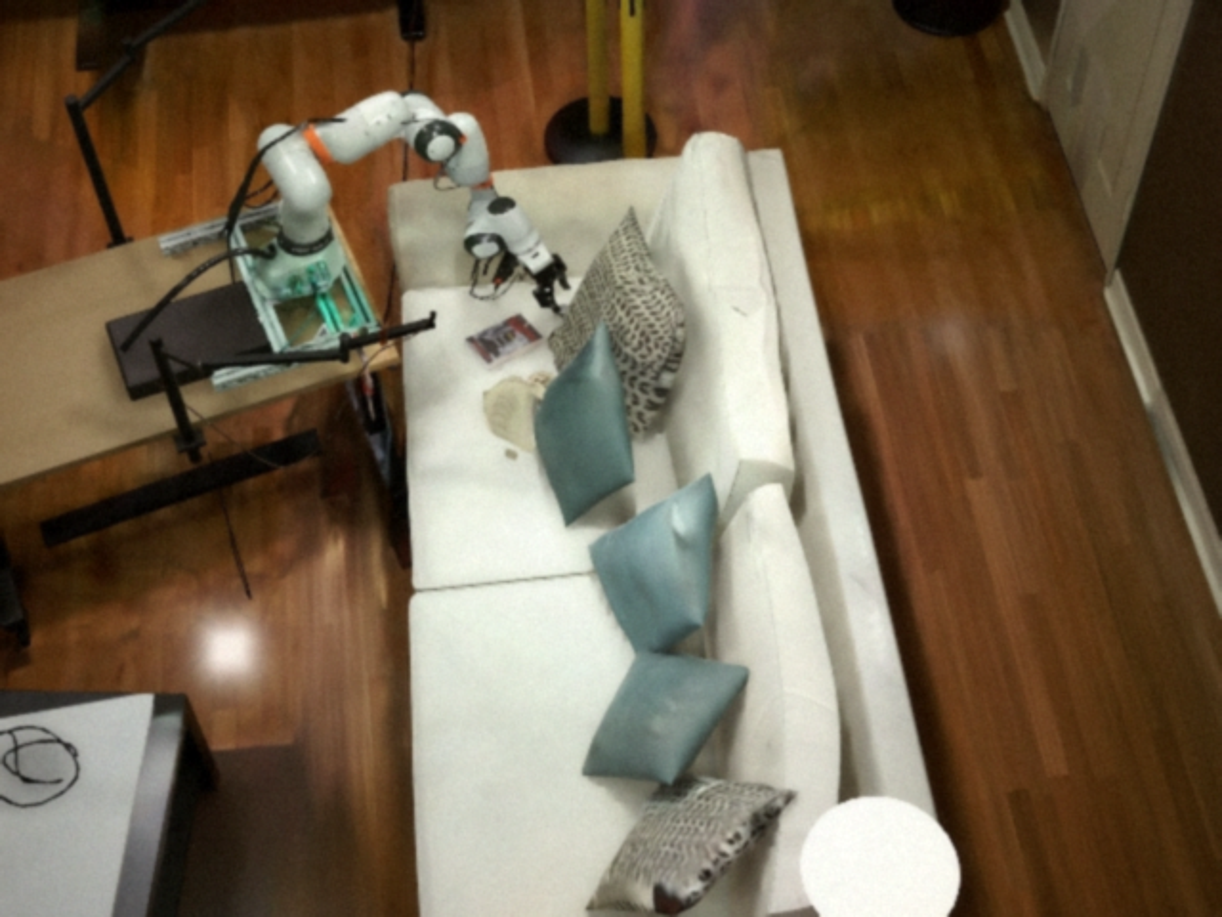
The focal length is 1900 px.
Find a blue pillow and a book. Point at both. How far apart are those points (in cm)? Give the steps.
Blue pillow: at (692, 690), depth ≈ 403.6 cm
Book: at (484, 344), depth ≈ 484.1 cm
Offset across the image ≈ 92.8 cm
Depth offset = 484.1 − 403.6 = 80.5 cm
Straight-line distance = √(offset across the image² + depth offset²) = √(92.8² + 80.5²) = 122.8 cm
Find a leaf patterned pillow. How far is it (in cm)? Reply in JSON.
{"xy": [676, 845], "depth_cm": 380.9}
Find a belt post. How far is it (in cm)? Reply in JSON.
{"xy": [634, 41], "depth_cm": 502.1}
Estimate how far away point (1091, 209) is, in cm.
566.5
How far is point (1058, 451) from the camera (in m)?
5.250
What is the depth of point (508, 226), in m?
4.687
